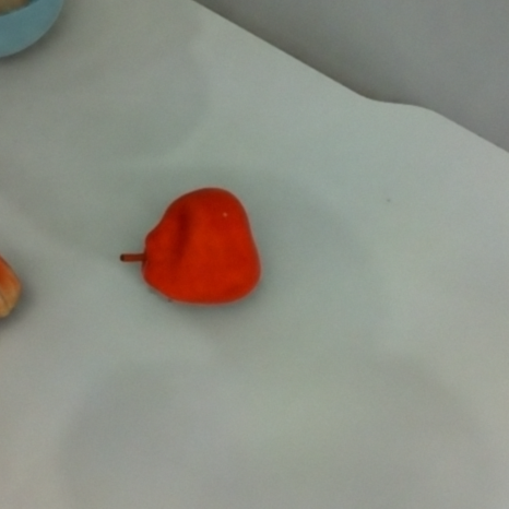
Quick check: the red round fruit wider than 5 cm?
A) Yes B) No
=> A
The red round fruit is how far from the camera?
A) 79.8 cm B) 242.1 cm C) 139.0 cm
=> A
